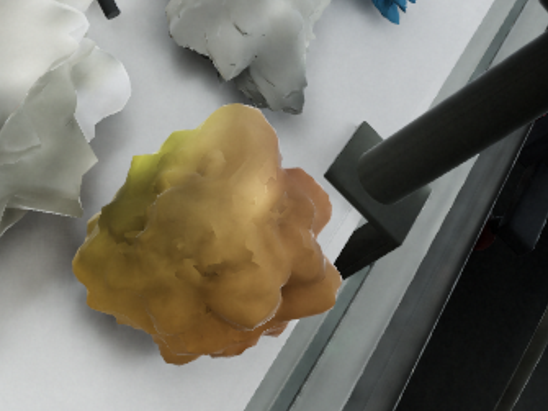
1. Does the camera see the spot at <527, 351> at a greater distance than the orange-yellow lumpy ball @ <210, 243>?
yes
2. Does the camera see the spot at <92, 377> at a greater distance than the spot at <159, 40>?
no
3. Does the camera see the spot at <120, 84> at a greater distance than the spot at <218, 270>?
yes
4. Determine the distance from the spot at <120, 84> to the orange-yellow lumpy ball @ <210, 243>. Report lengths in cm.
approx. 9.0 centimeters
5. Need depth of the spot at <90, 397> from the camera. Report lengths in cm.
approx. 31.1 centimeters
